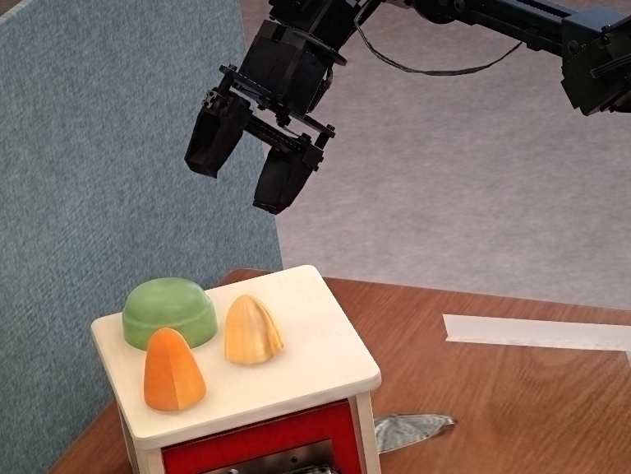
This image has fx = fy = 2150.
Question: How long would a straight line from the spot at x=111, y=280 to the spot at x=518, y=231 be in m?
Answer: about 1.56 m

Question: How long would a straight line from the spot at x=442, y=11 to the spot at x=578, y=89 be in m?
Answer: about 0.16 m

Question: How long would a straight line from the spot at x=487, y=153 to the spot at x=6, y=266 be in m?
Answer: about 1.90 m

Question: How much farther off is the spot at x=111, y=280 than the spot at x=578, y=89 in m?
Answer: about 0.35 m

Question: Say the depth of the spot at x=6, y=266. I need it in m.
Answer: about 1.34 m

Question: Quick one: depth of the spot at x=442, y=11 in m?
Answer: about 1.25 m

